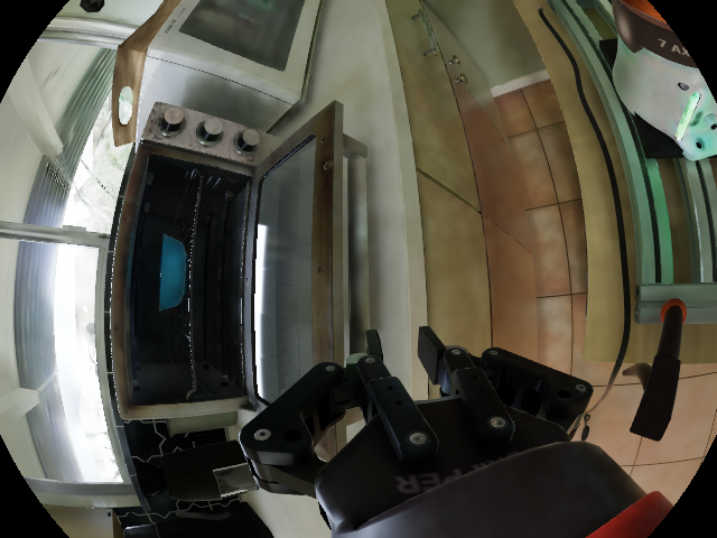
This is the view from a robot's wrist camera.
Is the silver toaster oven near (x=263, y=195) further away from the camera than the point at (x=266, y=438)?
Yep
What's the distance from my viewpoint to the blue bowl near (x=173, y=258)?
~30.7cm
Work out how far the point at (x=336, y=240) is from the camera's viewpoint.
~22.0cm
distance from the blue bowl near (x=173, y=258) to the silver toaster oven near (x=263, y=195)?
~15.2cm
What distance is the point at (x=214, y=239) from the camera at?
~52.4cm
